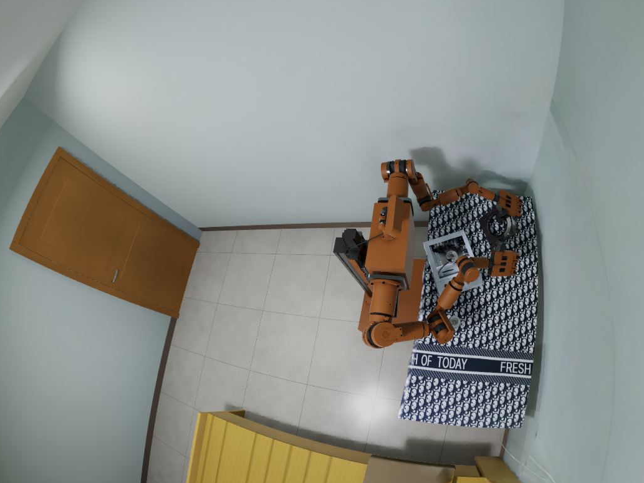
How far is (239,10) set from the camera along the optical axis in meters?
0.99

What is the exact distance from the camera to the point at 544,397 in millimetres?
1099

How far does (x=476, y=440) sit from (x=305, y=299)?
192.6cm

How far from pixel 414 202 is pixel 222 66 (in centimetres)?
167.6

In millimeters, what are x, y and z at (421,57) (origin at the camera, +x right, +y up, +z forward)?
(466, 832, 1110)

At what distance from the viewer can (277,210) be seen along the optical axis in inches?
108.31

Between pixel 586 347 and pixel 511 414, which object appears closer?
pixel 586 347

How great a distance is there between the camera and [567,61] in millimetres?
788

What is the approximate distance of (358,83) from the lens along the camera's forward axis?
1.32 meters

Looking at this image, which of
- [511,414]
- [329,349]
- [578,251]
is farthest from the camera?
[329,349]

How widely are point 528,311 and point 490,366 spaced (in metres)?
0.36

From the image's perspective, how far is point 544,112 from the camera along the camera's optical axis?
3.787 ft

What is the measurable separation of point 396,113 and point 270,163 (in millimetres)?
1001

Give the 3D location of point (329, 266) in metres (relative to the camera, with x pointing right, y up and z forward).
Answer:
(0.070, -0.231, 2.722)

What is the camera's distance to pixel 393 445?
1.85 meters

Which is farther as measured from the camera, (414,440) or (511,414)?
(414,440)

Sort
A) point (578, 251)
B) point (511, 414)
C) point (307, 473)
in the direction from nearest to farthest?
point (578, 251) → point (511, 414) → point (307, 473)

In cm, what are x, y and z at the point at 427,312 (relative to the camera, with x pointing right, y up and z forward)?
(59.4, -39.1, 153.8)

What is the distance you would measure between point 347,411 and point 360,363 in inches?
16.11

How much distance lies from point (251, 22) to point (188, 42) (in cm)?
36.7

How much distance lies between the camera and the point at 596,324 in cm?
74.7

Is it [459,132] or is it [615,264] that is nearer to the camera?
[615,264]

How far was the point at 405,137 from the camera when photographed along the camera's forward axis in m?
1.62
